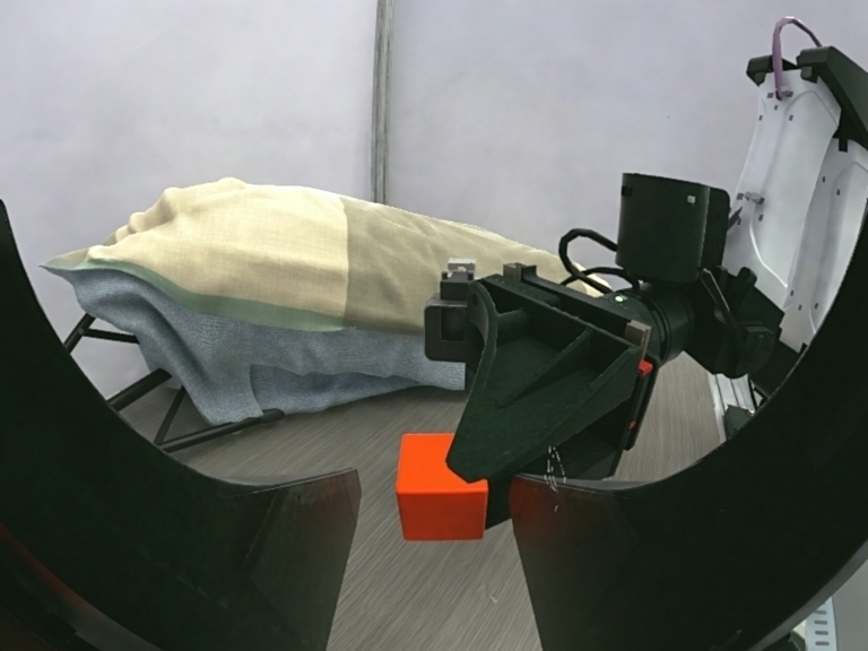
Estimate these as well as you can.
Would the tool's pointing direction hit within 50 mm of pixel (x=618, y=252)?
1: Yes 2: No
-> 2
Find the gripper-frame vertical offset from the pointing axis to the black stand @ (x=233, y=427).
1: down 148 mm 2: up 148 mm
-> 1
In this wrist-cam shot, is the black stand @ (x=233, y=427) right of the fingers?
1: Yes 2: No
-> 2
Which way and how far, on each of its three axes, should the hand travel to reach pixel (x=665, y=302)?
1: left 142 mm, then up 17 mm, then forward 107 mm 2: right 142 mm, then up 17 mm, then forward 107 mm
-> 2
